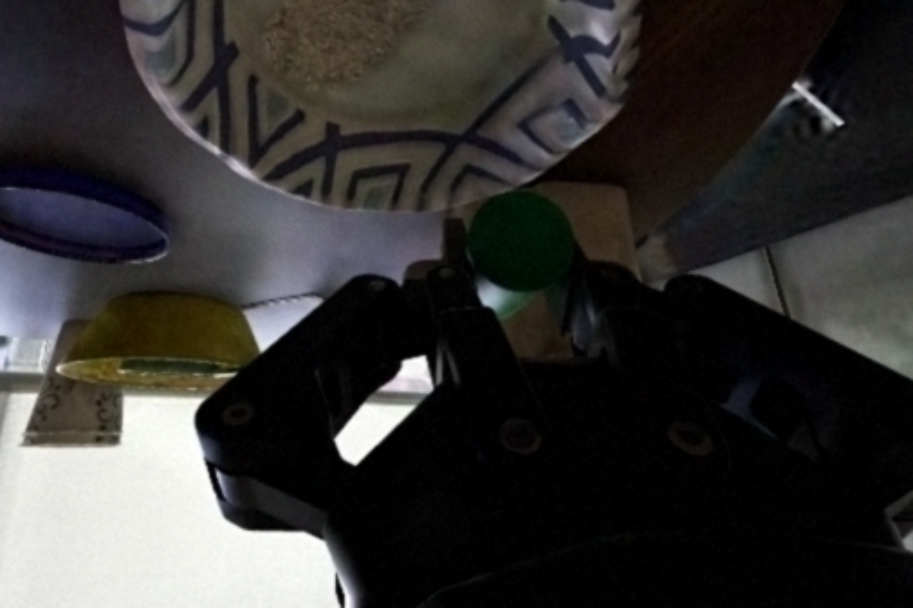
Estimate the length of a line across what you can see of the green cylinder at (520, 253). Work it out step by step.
Physical size: about 2.9 cm
Opposite edges: (483, 203), (546, 288)
Size in the image = sqrt((546 - 483)^2 + (288 - 203)^2) = 106 px
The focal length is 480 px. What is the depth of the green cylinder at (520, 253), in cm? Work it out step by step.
Depth = focal length * physical size / size in the image = 480 * 2.9 / 106 = 13.1 cm
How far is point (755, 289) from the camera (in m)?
1.302
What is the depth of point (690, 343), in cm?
11.9
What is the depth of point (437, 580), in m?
0.061
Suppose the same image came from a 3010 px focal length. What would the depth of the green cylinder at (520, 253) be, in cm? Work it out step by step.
Depth = focal length * physical size / size in the image = 3010 * 2.9 / 106 = 82.3 cm
